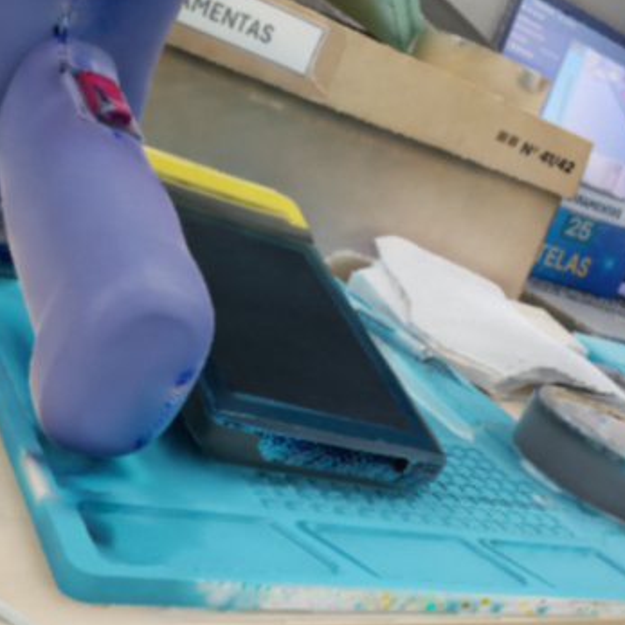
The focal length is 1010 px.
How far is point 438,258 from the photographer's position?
0.613 meters

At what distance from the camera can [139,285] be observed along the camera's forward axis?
24.7cm

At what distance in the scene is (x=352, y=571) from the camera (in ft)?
0.823

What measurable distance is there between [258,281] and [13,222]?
97 mm

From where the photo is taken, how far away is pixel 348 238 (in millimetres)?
603

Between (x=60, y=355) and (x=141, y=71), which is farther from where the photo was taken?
(x=141, y=71)

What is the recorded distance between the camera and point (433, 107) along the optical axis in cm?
57.7

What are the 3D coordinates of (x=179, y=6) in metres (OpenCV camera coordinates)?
(-0.047, -0.109, 0.373)

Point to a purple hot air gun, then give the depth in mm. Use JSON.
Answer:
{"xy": [27, 143], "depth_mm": 311}

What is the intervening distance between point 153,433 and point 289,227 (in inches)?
7.47

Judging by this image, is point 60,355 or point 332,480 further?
point 332,480

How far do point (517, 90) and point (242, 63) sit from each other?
19.8 cm

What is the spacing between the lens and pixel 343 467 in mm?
296

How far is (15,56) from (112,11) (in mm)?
34

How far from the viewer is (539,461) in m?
0.382

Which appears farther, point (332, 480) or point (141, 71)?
point (141, 71)

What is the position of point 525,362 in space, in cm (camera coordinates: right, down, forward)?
(10.6, 2.5, 49.2)

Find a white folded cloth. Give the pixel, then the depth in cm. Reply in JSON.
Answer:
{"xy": [395, 287], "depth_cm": 56.3}

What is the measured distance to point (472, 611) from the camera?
0.266m
